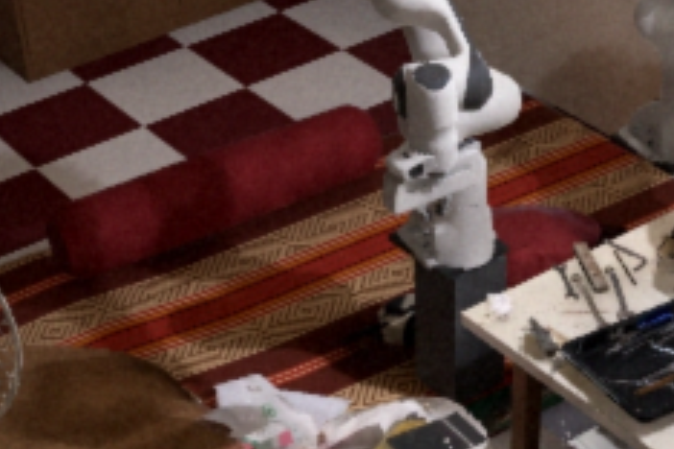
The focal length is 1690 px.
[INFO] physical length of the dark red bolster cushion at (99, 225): 0.91 m
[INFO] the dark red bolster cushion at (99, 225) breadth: 0.20 m
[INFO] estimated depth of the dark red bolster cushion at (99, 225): 4.10 m
